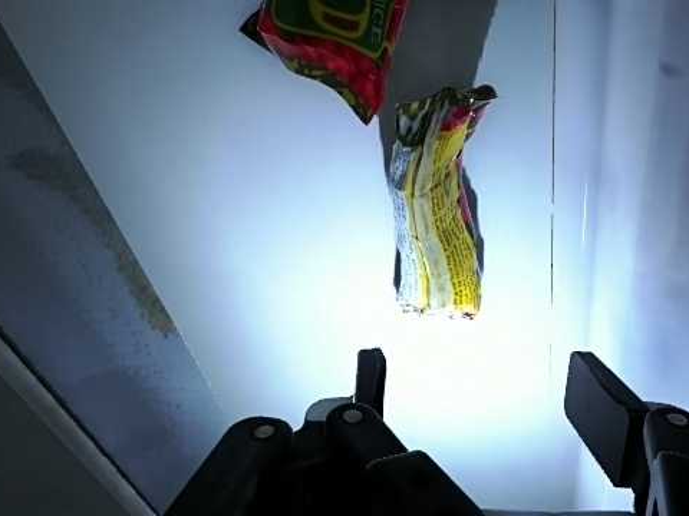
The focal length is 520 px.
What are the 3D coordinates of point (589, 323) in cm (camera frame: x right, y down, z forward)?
(16.3, 4.3, 33.9)

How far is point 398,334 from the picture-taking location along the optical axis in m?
0.39

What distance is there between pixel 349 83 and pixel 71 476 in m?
0.18

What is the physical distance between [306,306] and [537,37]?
0.754 feet

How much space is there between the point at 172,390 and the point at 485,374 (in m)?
0.26

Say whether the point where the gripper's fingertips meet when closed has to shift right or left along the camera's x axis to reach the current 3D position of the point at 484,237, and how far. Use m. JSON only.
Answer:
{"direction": "right", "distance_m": 0.048}

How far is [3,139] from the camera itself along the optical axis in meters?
0.14

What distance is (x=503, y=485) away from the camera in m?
0.49

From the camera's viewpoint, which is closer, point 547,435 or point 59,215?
point 59,215

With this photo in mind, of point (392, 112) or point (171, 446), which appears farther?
point (392, 112)

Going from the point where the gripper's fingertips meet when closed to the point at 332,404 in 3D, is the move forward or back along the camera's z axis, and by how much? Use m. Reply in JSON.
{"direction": "back", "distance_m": 0.034}

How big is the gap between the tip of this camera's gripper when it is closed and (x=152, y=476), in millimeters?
118

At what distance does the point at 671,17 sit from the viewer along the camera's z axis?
6.71 inches

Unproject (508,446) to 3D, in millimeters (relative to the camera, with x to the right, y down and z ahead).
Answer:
(144, 165, 449)

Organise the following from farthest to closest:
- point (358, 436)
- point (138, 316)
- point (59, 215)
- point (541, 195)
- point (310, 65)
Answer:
point (541, 195)
point (310, 65)
point (138, 316)
point (59, 215)
point (358, 436)

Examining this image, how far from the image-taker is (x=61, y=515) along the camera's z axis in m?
0.19

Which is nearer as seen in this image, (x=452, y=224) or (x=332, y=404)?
(x=332, y=404)

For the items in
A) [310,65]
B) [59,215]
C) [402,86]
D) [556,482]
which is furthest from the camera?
[556,482]

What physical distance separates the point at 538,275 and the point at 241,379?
259 mm

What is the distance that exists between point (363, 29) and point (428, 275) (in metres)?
0.14

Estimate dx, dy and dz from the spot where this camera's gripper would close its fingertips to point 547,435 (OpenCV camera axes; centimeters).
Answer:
(13.2, 11.3, 26.7)

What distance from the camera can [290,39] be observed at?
0.724ft

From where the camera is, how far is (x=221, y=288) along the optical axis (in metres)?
0.39

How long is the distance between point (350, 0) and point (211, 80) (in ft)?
0.37

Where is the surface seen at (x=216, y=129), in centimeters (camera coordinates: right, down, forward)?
(-7.4, -7.4, 30.6)

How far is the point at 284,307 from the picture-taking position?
38.7 centimetres

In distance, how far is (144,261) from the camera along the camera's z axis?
38.1 cm
